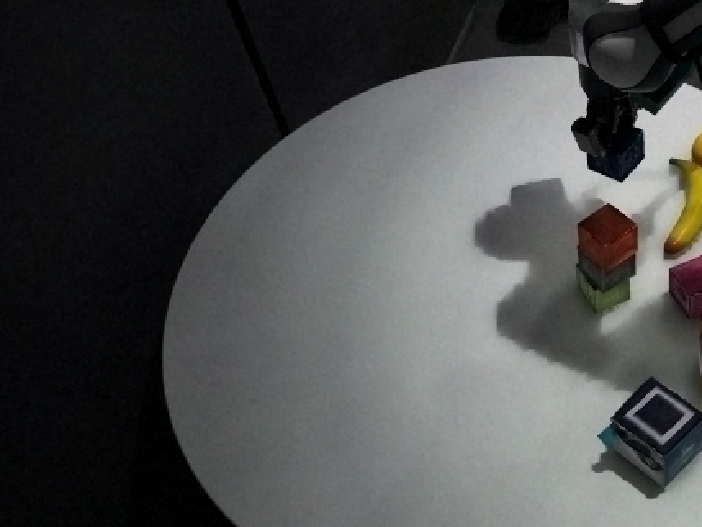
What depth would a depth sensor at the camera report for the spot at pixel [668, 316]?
approx. 1.28 meters
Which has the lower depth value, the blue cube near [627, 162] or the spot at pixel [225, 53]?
the blue cube near [627, 162]
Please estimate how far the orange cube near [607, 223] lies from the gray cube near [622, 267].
approx. 0.08 meters
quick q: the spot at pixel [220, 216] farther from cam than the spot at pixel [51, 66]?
yep
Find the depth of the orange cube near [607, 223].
approx. 1.20 meters
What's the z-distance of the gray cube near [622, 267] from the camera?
approx. 1.25 meters
